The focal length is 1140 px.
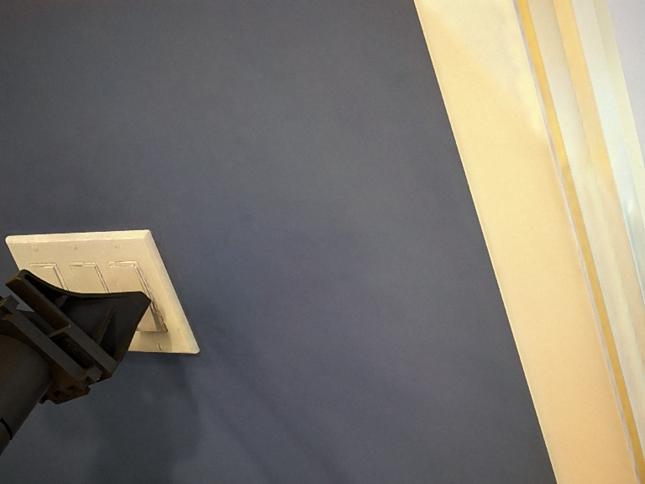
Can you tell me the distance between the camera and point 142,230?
890 mm

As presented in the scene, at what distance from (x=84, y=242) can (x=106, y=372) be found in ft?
0.439

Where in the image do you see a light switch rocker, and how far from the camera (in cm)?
[86,281], 94.5 cm

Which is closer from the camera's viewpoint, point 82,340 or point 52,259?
point 82,340

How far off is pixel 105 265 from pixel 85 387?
124 mm

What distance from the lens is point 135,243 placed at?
0.893 m

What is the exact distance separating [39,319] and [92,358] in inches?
3.25

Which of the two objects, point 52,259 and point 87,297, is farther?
point 52,259

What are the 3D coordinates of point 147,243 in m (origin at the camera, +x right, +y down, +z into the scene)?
(-0.136, 0.001, 0.888)

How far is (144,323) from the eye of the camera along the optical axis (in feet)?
3.053

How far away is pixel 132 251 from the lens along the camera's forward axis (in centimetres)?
90.0

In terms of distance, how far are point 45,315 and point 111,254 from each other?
0.349ft

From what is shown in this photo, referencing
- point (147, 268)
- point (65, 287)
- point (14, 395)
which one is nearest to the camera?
point (14, 395)

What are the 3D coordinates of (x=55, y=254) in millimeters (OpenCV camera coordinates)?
(-221, 10, 947)

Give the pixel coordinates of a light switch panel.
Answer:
[74, 253]

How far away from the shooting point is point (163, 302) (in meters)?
0.914

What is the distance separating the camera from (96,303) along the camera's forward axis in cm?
85.9

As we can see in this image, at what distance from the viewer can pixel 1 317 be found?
80.2 cm

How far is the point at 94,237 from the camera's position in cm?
91.5
